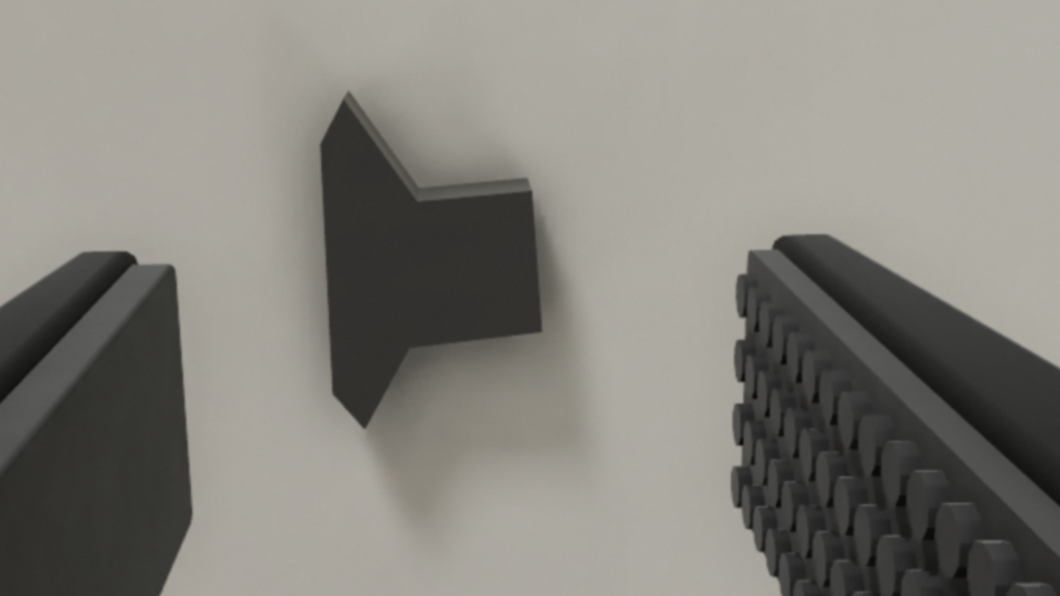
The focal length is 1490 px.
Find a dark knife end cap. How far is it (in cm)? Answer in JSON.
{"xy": [405, 266], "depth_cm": 15.3}
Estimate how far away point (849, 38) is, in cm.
15.6
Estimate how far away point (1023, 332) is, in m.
0.164
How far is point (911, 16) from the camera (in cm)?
15.5
